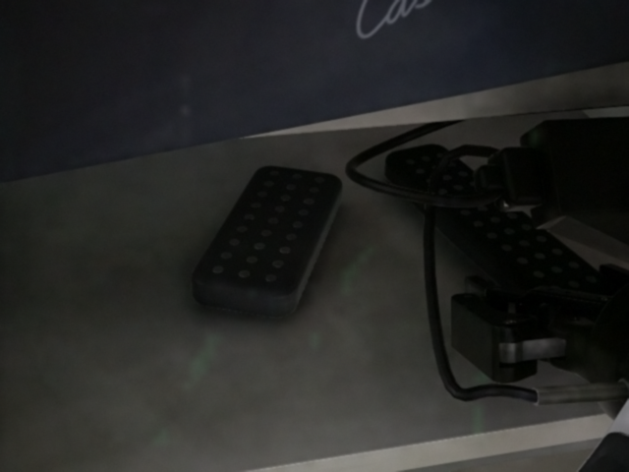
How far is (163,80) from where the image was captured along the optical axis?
19.2 centimetres

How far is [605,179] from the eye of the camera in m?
0.28

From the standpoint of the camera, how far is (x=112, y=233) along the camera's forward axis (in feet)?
1.75

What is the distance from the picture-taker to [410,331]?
1.507ft

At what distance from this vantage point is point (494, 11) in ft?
0.71

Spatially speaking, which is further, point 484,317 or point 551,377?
point 551,377

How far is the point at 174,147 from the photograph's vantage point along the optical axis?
8.09 inches

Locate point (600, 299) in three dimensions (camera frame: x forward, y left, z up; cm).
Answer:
(38.1, -13.1, -2.9)

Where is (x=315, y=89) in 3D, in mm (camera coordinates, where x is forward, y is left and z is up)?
(211, 0, 37)

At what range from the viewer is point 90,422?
1.310 feet

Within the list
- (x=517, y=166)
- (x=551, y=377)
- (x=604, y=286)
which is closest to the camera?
(x=517, y=166)

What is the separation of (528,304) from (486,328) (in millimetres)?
43

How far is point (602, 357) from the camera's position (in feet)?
1.11

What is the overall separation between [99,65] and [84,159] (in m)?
0.03

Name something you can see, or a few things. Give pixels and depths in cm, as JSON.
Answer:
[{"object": "short remote control", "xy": [261, 281], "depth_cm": 46.2}]

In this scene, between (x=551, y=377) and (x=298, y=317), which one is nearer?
(x=551, y=377)

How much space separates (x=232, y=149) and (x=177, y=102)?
433 mm
